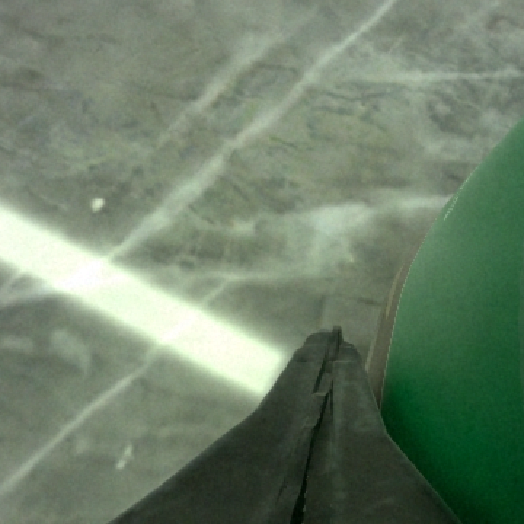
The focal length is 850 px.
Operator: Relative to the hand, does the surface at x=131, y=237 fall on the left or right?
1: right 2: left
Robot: 2
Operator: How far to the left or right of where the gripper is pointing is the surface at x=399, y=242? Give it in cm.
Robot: 1.2 cm right
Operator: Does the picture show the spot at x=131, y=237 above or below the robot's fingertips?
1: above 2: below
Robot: 1
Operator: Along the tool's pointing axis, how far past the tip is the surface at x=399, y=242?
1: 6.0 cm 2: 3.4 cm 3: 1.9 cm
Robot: 2
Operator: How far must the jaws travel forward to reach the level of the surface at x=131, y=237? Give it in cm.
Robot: 2.9 cm
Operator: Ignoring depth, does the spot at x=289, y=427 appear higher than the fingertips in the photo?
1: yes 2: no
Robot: 2
